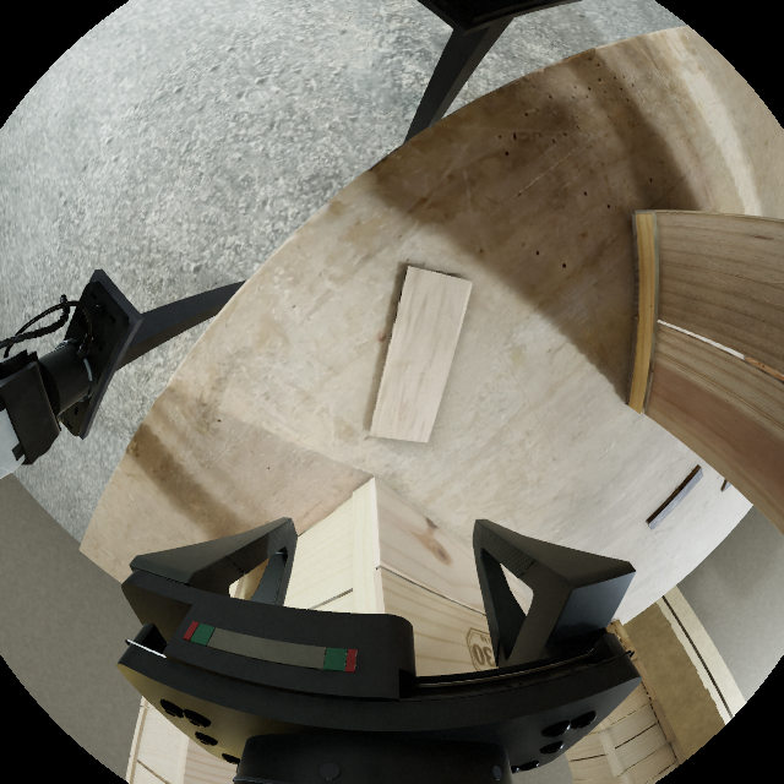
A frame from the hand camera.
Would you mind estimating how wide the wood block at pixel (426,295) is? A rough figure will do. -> Something like 6 centimetres.
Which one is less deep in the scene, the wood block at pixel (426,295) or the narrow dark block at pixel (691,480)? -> The wood block is in front.
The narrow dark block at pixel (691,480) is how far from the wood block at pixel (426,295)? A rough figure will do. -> 62 centimetres
